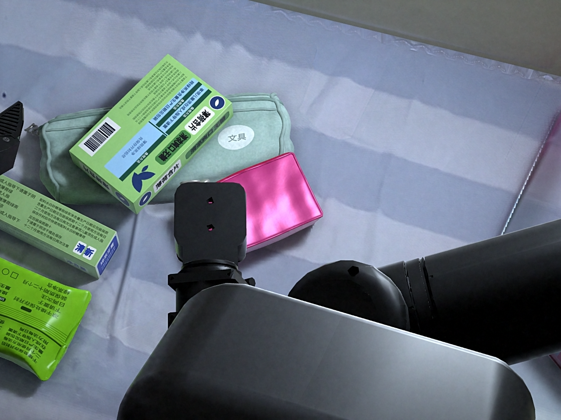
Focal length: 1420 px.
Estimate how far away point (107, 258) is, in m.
1.199
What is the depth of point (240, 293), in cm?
55.9
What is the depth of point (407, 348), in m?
0.546
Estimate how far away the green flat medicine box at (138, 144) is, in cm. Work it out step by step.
Physical size ≈ 12.6 cm
Edges: (100, 185), (202, 80)
Apparent size = sqrt((202 - 100)^2 + (185 - 80)^2) = 146 px
Distance = focal length * physical size / apparent size = 1420 * 12.6 / 146 = 122.5 cm
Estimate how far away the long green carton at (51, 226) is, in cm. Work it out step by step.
Physical size ≈ 4.5 cm
Edges: (40, 249), (62, 204)
Apparent size = sqrt((62 - 40)^2 + (249 - 204)^2) = 50 px
Distance = focal length * physical size / apparent size = 1420 * 4.5 / 50 = 127.8 cm
